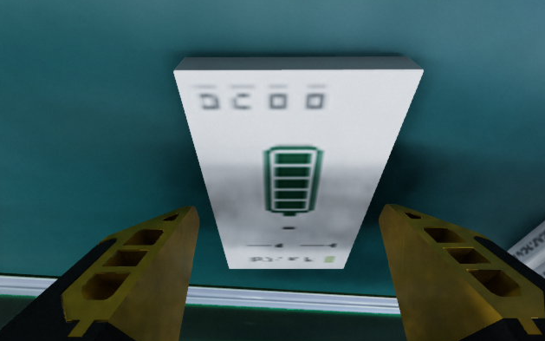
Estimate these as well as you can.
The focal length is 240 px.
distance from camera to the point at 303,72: 74 millimetres.
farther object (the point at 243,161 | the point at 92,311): The point at 243,161.
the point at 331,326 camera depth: 340 millimetres.
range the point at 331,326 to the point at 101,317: 357 millimetres.
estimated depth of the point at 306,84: 76 millimetres.
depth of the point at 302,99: 79 millimetres.
